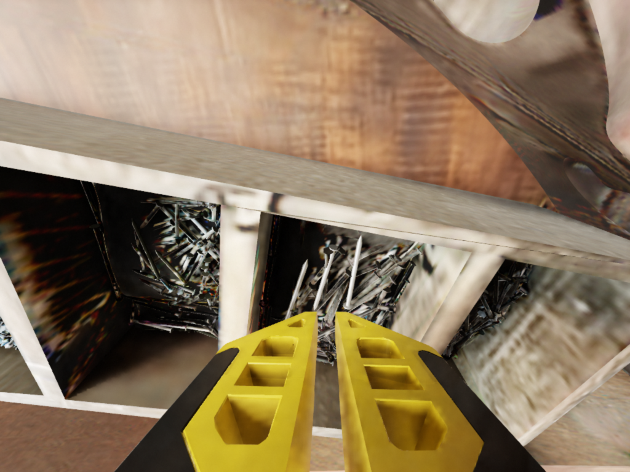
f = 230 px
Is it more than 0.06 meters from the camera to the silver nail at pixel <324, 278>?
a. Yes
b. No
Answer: a. Yes
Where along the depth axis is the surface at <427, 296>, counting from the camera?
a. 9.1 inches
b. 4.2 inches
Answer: b. 4.2 inches
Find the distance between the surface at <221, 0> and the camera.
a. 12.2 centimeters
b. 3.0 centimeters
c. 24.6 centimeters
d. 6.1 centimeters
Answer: a. 12.2 centimeters
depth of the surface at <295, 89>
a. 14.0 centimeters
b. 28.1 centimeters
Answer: a. 14.0 centimeters
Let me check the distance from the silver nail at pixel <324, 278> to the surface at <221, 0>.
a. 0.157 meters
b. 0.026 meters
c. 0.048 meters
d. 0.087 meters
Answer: a. 0.157 meters
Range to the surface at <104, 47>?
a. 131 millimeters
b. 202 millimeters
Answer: a. 131 millimeters
